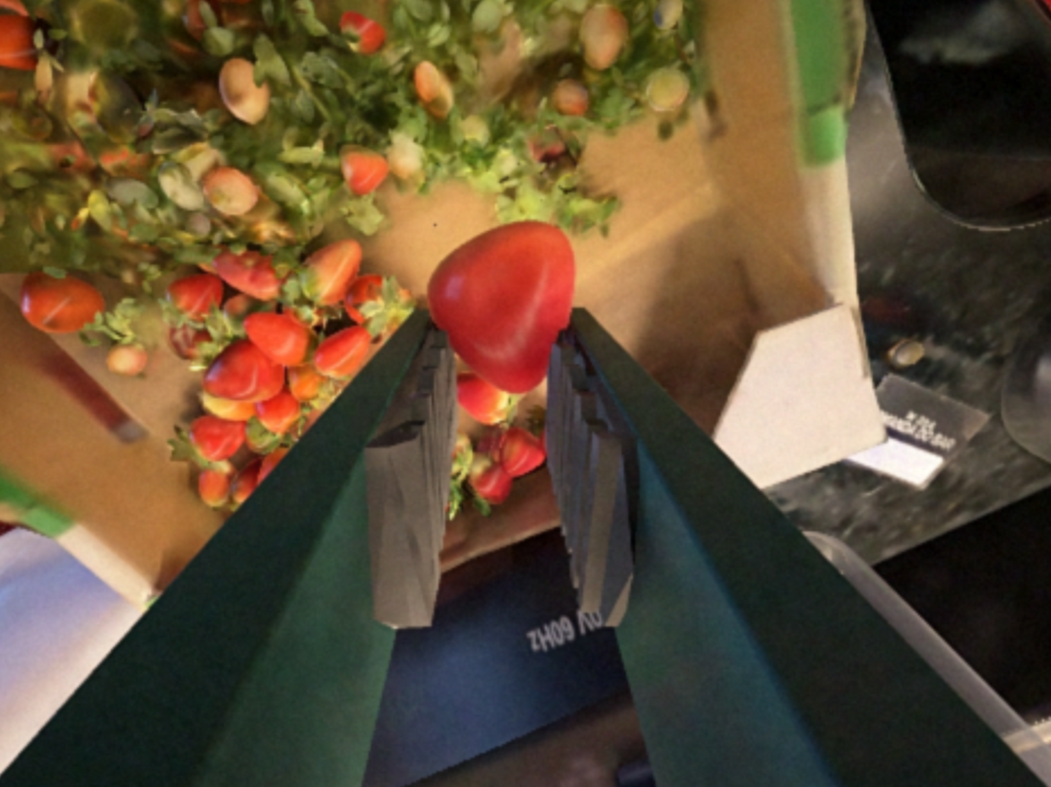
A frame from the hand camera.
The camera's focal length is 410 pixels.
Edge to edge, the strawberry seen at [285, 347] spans 0.8 inches.
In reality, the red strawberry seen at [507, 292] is 0.9 inches wide.
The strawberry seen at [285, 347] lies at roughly 7.3 inches from the camera.
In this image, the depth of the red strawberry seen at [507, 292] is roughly 2.3 inches.
